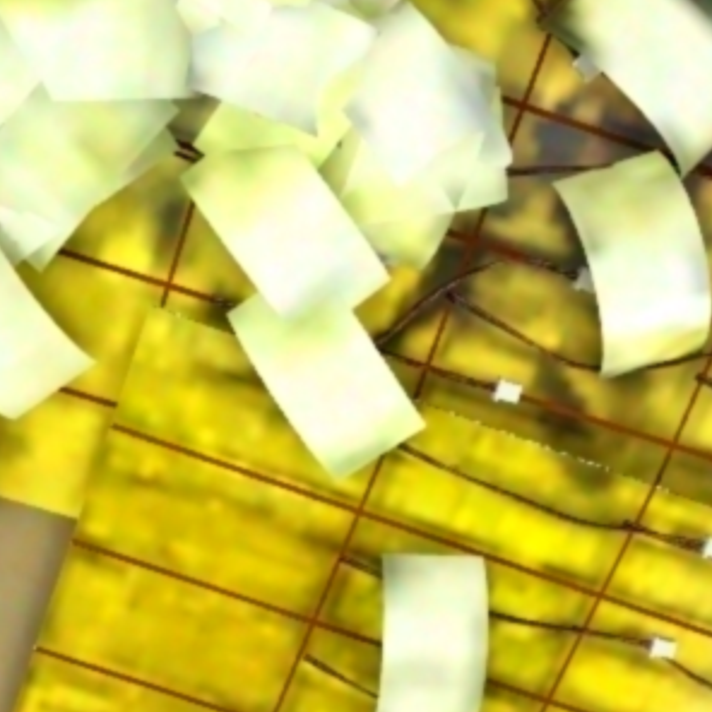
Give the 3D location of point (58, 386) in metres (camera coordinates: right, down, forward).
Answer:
(-0.053, 0.005, 0.213)

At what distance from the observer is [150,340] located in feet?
0.70

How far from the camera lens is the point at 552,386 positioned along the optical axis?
227 millimetres

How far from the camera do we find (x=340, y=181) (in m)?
0.20

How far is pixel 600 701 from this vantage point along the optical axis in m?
0.23

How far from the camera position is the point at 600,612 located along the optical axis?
0.23 metres

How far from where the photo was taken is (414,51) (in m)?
0.20

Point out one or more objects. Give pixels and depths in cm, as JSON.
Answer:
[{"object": "curled paper", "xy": [629, 39], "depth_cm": 20.5}]

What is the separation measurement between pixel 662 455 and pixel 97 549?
107 millimetres

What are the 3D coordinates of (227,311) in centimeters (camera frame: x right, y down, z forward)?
(-2.3, -0.8, 21.7)

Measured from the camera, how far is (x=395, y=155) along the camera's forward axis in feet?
0.66

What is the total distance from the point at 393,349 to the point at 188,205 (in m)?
0.04

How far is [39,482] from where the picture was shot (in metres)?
0.22
